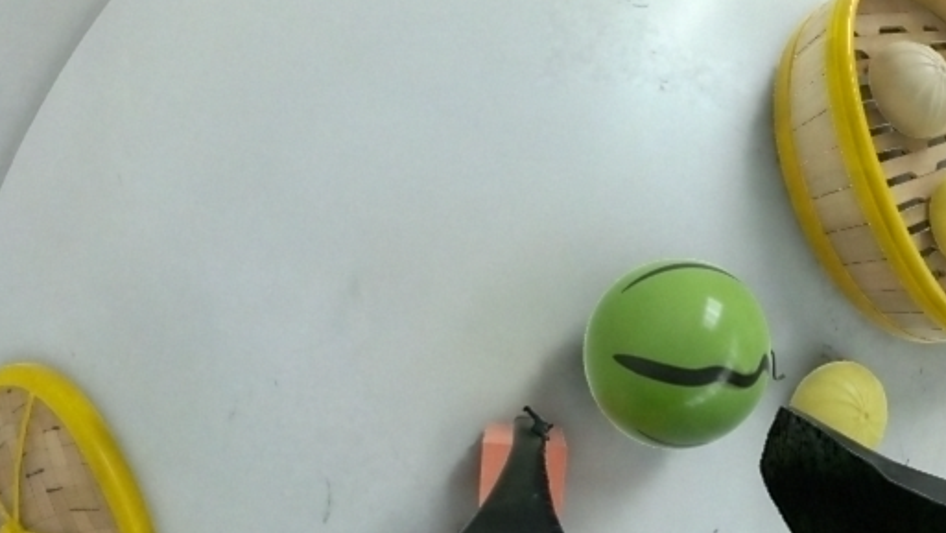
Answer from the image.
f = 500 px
The forward distance from the fingertips along the approach axis to the woven steamer lid is 5.7 cm.
Before approaching the woven steamer lid, the arm must first move 31.4 cm left and 12.2 cm down.
Relative to the gripper's fingertips, the white bun at (898, 71) is positioned 15.5 cm right, 12.6 cm up and 9.9 cm forward.
With respect to the fingers, the steamer basket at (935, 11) is located on the right.
